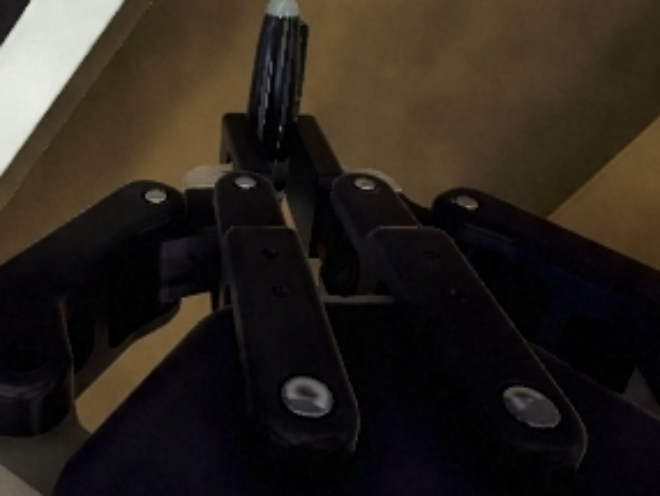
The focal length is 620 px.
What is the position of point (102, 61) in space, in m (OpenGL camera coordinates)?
(-0.066, 0.054, -0.164)

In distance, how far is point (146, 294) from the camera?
11.9 centimetres

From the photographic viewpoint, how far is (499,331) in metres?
0.093

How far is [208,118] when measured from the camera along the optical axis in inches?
11.02

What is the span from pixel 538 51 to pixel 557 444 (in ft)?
0.859

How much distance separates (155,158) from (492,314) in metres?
0.221

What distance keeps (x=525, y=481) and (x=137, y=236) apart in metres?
0.064

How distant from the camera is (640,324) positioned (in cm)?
11.3

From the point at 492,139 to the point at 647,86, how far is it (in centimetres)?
7.4

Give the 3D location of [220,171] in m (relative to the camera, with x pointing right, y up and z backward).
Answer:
(-0.025, 0.017, -0.137)

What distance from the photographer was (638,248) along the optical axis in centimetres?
17.2

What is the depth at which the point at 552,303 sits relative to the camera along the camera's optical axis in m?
0.123

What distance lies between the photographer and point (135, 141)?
0.907ft

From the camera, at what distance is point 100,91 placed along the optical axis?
0.258m

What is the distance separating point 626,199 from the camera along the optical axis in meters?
0.179

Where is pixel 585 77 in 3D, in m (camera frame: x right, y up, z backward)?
(0.114, 0.084, -0.319)
